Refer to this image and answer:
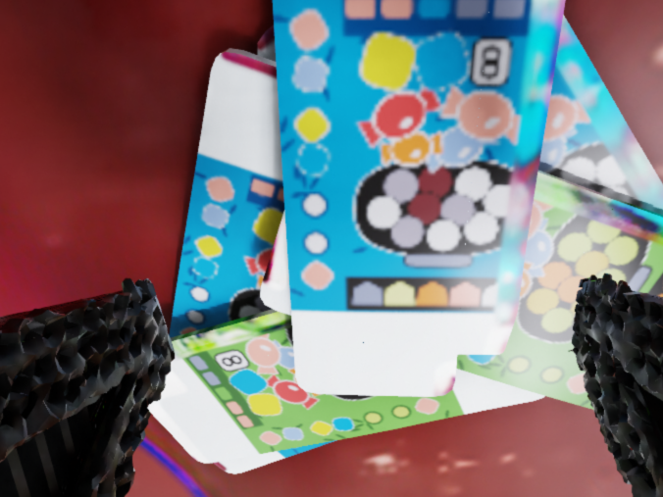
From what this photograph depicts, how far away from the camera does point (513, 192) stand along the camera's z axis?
0.12 meters

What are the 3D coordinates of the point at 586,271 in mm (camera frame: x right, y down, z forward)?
(65, 6, 135)

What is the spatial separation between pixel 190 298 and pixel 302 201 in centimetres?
6.0

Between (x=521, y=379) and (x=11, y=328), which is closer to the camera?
(x=11, y=328)

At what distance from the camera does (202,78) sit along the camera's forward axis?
5.26 inches

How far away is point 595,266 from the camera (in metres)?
0.13

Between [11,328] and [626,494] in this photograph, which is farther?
[626,494]

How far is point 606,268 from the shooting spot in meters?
0.13

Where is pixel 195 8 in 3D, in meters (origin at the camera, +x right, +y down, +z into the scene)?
(-0.031, -0.056, 0.124)

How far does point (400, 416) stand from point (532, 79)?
0.12 meters

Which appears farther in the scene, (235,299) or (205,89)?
(235,299)

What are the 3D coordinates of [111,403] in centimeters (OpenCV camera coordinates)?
(-3.3, 2.3, 8.3)

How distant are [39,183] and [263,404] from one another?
9.8 centimetres

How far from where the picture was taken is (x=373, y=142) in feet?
0.40

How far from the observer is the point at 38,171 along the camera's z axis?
158mm

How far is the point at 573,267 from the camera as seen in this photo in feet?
0.44

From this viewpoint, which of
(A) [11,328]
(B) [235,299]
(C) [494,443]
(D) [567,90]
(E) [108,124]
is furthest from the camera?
(C) [494,443]

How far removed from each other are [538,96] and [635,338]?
57 millimetres

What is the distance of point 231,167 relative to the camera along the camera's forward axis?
0.457 feet

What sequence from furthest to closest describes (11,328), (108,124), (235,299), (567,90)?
(235,299), (108,124), (567,90), (11,328)

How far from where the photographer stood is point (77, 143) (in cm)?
15.0

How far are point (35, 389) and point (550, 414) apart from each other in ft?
0.53
